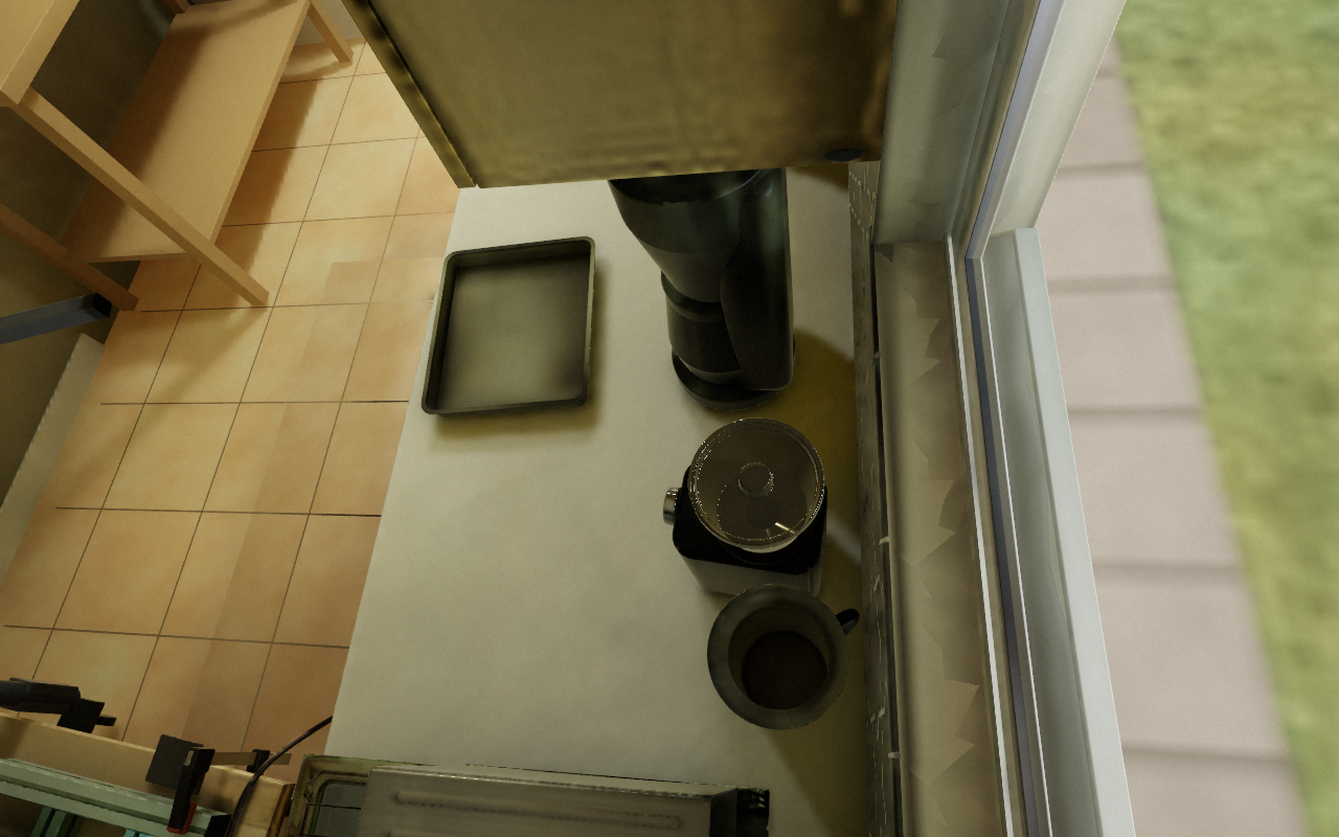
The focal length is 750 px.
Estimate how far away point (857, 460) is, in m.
0.945
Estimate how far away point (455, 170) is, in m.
0.638
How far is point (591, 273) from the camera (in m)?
1.108
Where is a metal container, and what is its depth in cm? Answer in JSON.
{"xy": [772, 634], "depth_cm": 86.8}
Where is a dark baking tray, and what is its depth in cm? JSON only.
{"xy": [539, 360], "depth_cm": 109.3}
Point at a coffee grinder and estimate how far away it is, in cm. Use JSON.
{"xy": [726, 529], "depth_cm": 66.8}
